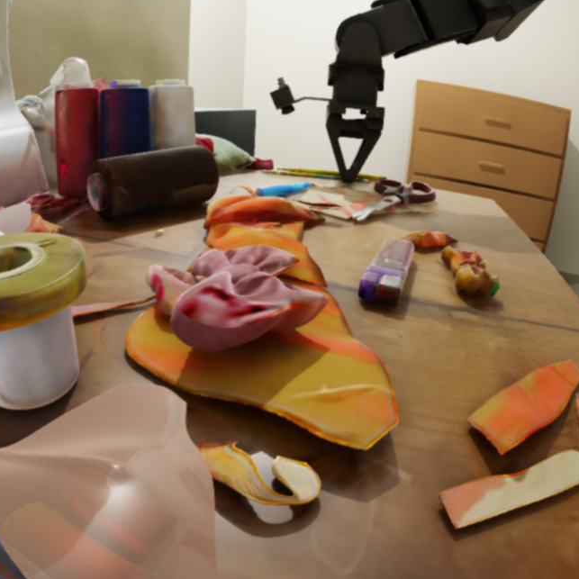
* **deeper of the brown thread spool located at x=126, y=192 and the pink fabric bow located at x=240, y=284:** the brown thread spool
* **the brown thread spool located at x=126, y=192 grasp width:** 5.0 centimetres
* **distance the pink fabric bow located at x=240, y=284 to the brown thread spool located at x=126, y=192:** 16.9 centimetres
